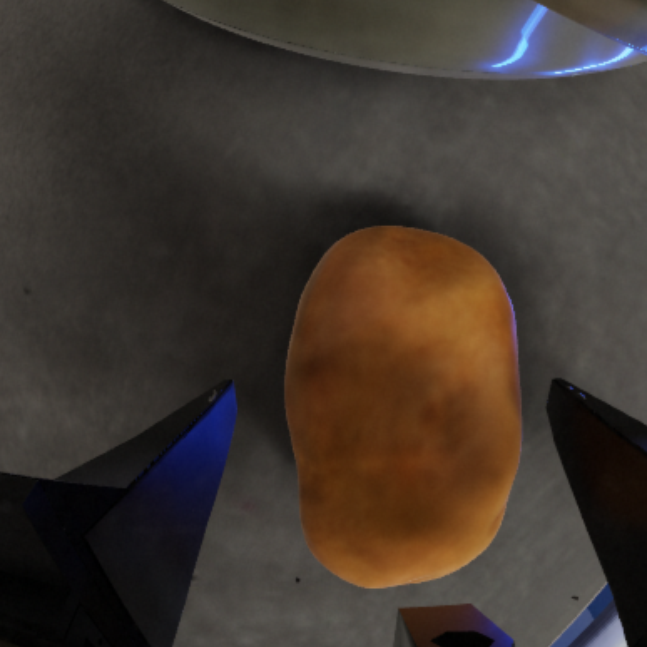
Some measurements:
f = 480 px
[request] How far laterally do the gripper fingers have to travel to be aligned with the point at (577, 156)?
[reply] right: 6.1 cm
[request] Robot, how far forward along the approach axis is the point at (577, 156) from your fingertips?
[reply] 3.8 cm
